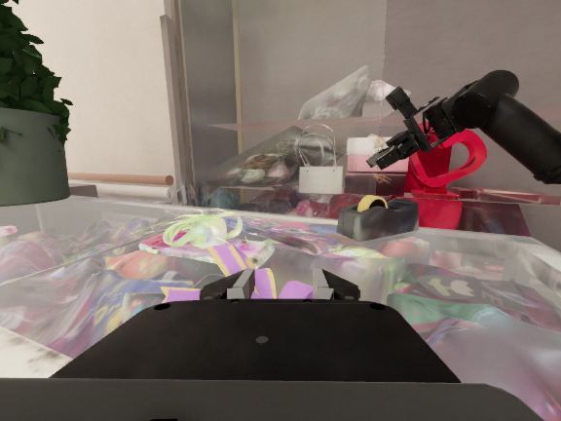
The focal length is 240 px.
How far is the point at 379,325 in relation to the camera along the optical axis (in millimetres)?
62

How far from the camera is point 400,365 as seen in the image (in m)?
0.047

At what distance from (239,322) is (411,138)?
0.610 m

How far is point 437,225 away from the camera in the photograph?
0.943 metres

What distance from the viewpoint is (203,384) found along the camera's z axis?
0.017 meters

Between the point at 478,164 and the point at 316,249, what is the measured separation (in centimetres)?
92.4

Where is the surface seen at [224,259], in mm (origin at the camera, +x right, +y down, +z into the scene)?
(-40, 37, 182)

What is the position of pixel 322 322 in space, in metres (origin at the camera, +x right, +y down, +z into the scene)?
(0.012, 0.031, 0.065)

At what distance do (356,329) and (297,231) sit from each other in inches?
12.80

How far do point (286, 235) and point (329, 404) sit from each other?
0.350 meters

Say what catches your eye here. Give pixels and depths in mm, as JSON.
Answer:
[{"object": "red looped decoration", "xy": [479, 148], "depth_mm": 851}, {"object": "pale pink disc", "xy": [13, 229], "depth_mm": 433}, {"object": "green ribbon bow", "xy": [201, 237], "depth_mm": 300}, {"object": "black tape dispenser", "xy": [380, 222], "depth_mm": 375}]

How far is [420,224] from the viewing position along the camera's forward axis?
969 mm

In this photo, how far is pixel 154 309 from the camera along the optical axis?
0.077m

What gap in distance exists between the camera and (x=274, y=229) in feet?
1.303

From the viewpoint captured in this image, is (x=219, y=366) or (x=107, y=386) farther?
(x=219, y=366)

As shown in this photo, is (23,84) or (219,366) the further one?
(23,84)

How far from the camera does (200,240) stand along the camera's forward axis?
11.64 inches

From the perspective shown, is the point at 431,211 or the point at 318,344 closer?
the point at 318,344
